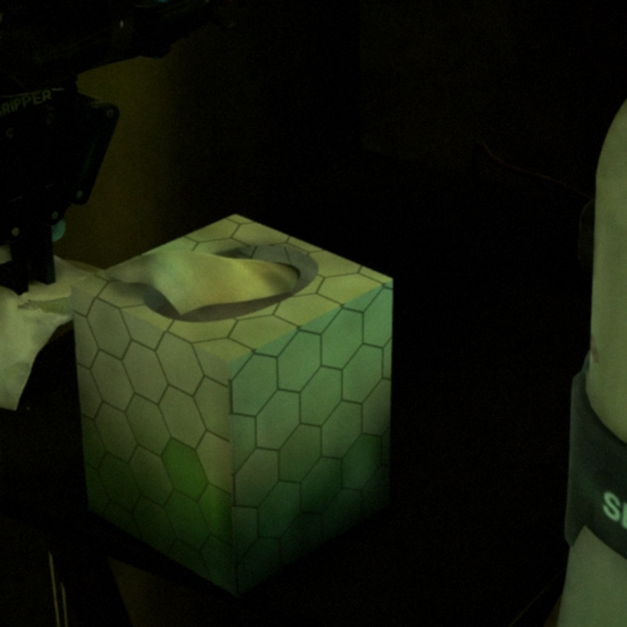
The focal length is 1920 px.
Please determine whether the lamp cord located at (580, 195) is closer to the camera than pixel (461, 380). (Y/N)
N
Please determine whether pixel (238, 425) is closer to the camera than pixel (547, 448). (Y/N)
Y
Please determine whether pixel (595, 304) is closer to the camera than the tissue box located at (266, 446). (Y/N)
Y
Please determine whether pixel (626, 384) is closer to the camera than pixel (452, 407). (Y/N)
Y
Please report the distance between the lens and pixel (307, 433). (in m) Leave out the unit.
0.902
